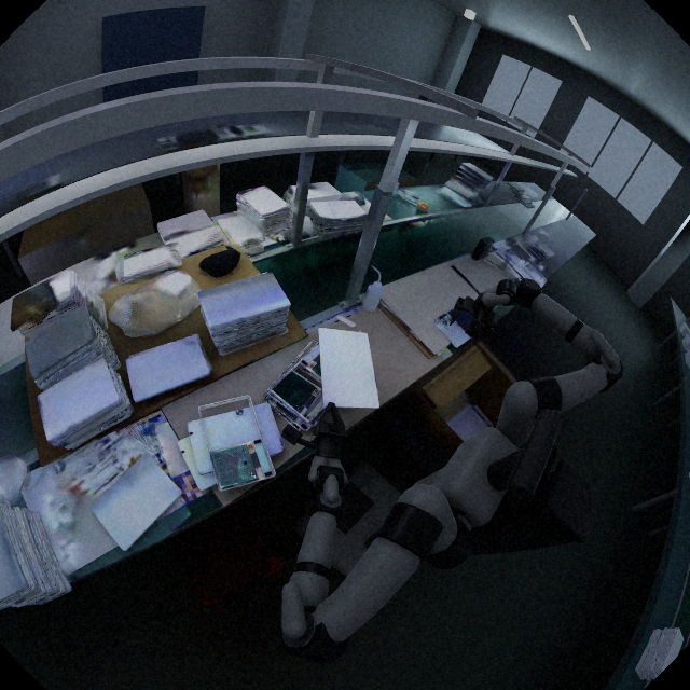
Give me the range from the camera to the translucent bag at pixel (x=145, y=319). 91.6cm.
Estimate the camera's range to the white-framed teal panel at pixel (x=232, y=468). 73.2cm.
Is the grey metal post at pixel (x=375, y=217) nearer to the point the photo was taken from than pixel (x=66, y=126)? Nope.
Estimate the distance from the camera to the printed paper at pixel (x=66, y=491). 56.8cm.
